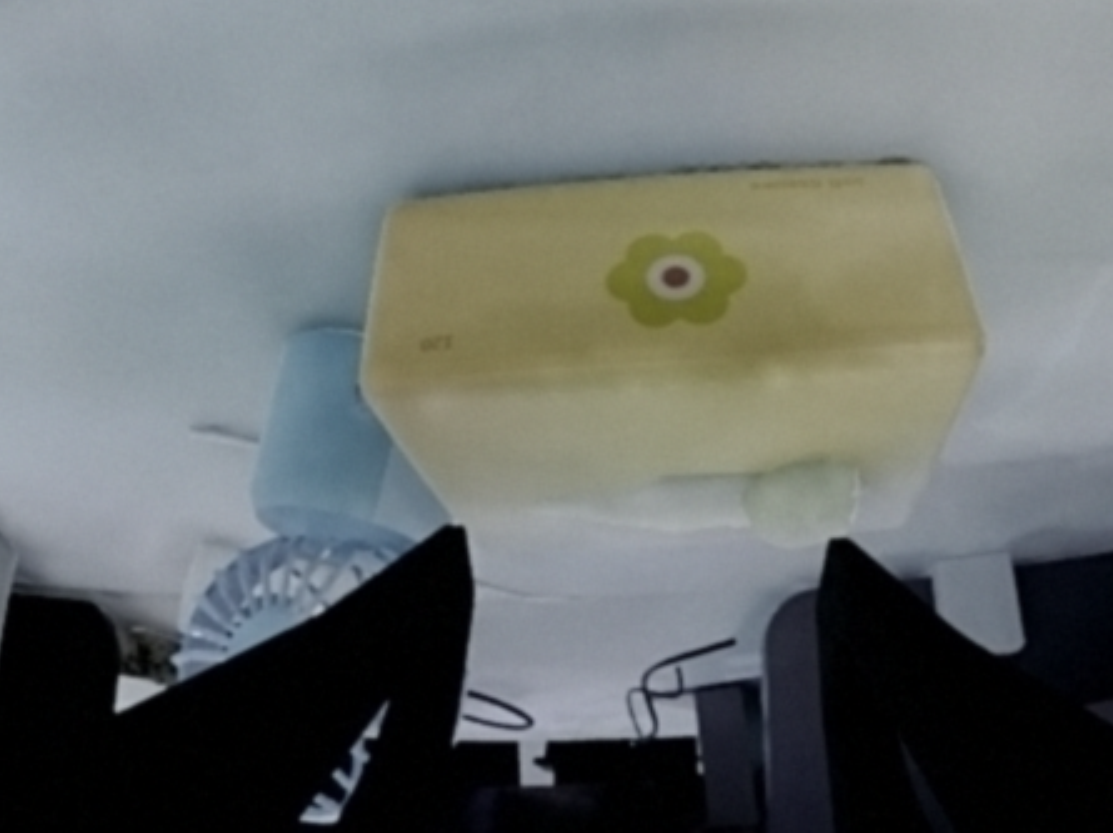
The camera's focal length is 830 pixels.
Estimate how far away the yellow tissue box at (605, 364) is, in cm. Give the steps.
Physical size ≈ 12.5 cm
Edges: (360, 375), (984, 349)
Size in the image = √((984 − 360)² + (375 − 349)²) = 625 px
Distance from the camera = focal length × physical size ÷ size in the image = 830 × 12.5 ÷ 625 = 16.6 cm
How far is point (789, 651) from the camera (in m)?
0.405
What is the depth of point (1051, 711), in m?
0.061
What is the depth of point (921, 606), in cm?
8.5
